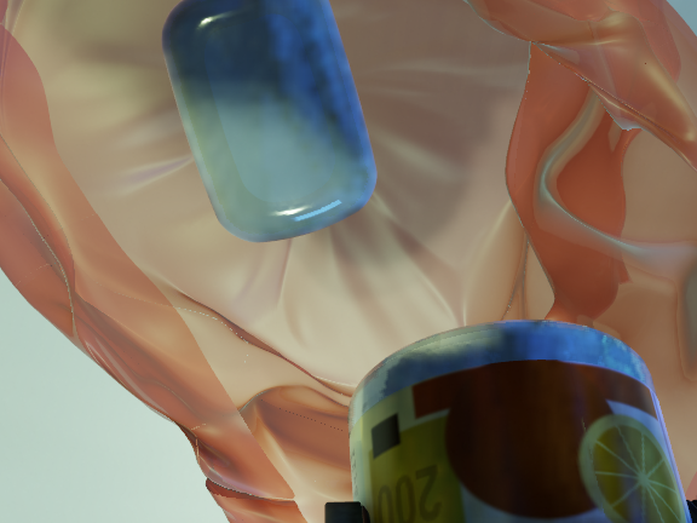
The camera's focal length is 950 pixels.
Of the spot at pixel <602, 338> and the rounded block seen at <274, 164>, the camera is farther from the rounded block seen at <274, 164>.
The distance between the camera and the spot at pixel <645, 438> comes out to 151 mm.
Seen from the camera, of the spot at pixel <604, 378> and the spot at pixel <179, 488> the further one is the spot at pixel <179, 488>.
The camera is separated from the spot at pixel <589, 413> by 147 mm.
